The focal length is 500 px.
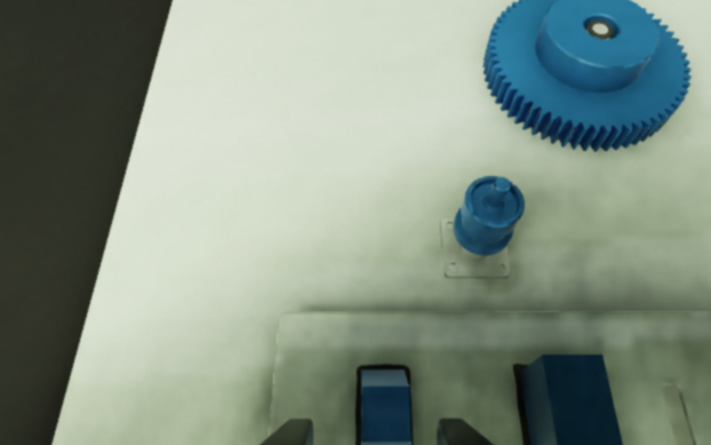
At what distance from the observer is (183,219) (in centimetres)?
14.3

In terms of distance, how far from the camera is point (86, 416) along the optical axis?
0.120 meters

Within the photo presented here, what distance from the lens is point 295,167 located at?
15.1cm

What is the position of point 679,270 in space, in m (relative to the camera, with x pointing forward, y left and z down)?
(0.133, -0.087, 0.013)

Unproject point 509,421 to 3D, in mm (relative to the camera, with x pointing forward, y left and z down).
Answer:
(109, -33, 43)

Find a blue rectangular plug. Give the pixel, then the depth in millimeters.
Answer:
(575, 431), 93 millimeters

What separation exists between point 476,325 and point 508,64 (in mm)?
84

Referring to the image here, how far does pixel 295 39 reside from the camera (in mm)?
175

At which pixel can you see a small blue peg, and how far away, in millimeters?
(498, 217), 113 millimeters

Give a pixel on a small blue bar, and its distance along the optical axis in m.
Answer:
(385, 386), 0.097 m

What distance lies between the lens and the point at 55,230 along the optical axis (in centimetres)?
15.0

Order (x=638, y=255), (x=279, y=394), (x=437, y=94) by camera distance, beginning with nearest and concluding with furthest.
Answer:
(x=279, y=394), (x=638, y=255), (x=437, y=94)

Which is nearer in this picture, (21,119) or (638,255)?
(638,255)

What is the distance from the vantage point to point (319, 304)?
13.1cm

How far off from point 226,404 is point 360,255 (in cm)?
4.9

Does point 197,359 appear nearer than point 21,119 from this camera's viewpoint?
Yes

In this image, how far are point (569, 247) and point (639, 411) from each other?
4.4 cm

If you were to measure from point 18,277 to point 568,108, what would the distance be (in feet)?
0.540

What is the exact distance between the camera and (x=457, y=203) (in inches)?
5.67

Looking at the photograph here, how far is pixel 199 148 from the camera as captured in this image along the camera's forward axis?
0.155 meters
